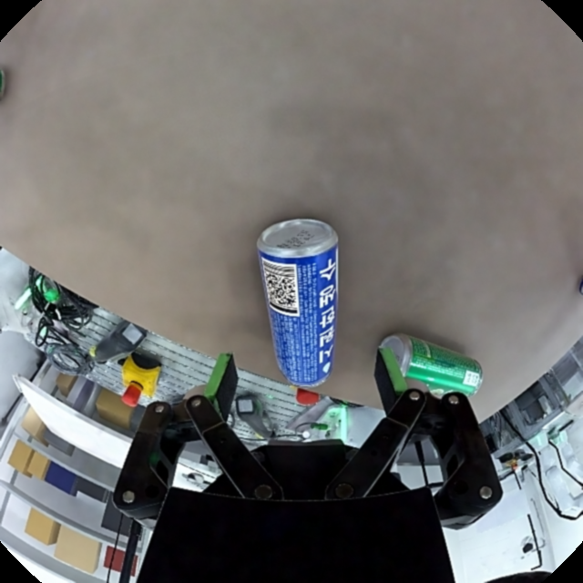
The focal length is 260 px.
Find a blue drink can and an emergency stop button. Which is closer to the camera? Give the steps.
Blue drink can: at (299, 285), depth: about 15.8 cm
Emergency stop button: at (133, 371), depth: about 43.4 cm
Compare the depths: 15.8 < 43.4
Closer: blue drink can
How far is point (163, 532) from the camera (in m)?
0.03
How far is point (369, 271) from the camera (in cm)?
21.2
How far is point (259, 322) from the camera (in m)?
0.25
